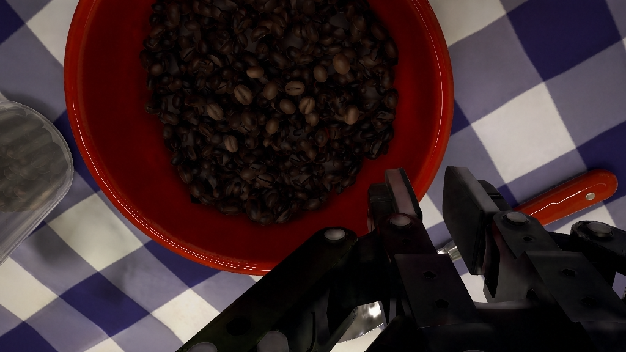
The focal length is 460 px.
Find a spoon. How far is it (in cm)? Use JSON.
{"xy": [598, 190], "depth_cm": 25.3}
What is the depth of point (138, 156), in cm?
22.9
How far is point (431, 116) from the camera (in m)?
0.196
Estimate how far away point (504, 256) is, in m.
0.115
